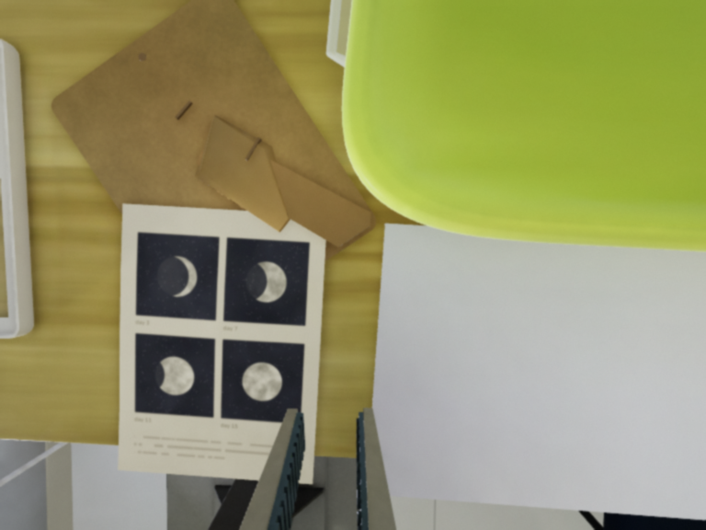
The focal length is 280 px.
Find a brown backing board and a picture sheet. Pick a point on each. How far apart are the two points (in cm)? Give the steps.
Brown backing board: pixel (209, 98), depth: about 21.0 cm
Picture sheet: pixel (211, 284), depth: about 21.3 cm
Gap in the image plane: about 13.8 cm
Depth gap = 21.3 - 21.0 = 0.3 cm
Distance = sqrt(gap in the image plane^2 + depth gap^2) = sqrt(13.8^2 + 0.3^2) = 13.8 cm
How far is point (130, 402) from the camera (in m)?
0.22
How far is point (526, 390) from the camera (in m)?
0.21
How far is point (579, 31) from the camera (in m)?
0.14
